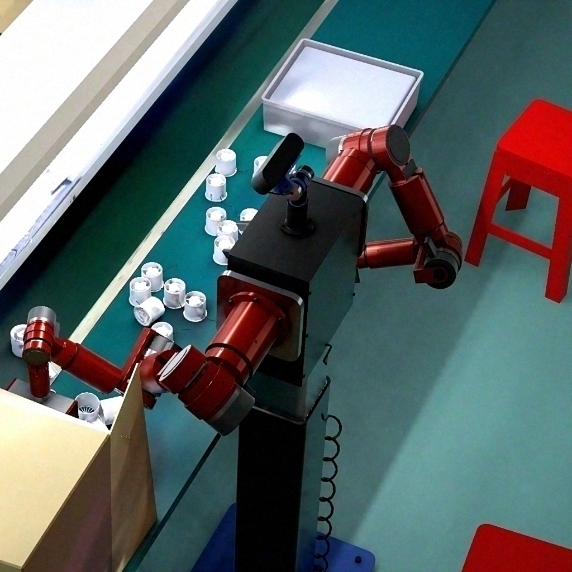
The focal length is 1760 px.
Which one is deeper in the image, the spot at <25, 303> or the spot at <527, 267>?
The more distant is the spot at <527, 267>.

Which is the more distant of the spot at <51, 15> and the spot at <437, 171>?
The spot at <437, 171>, I'd say.

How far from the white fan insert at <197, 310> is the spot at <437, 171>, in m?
About 1.8 metres.

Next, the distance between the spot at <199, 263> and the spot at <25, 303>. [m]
approx 0.4 metres

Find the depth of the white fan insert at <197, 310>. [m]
Roughly 4.2 metres from the viewpoint.

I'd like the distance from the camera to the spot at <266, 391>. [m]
Its depth is about 3.9 metres.

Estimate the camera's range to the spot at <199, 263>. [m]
Roughly 4.4 metres from the viewpoint.

